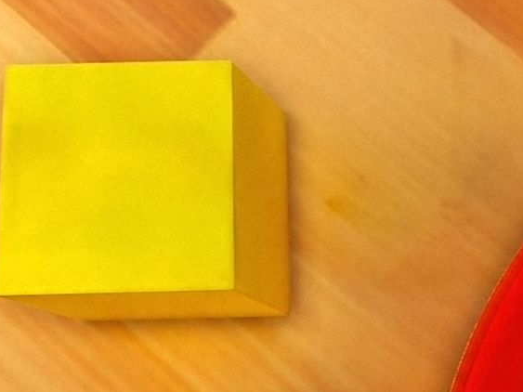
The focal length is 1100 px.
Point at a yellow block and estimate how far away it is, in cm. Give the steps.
Location: (206, 188)
Endpoints: (137, 62), (143, 319)
Span in the image = sqrt((143 - 137)**2 + (319 - 62)**2) = 257 px
Actual span ~ 4.5 cm
Distance = focal length * actual span / span in the image = 1100 * 4.5 / 257 = 19.3 cm
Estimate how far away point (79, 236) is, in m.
0.180
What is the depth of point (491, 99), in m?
0.215
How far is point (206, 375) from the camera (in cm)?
20.0
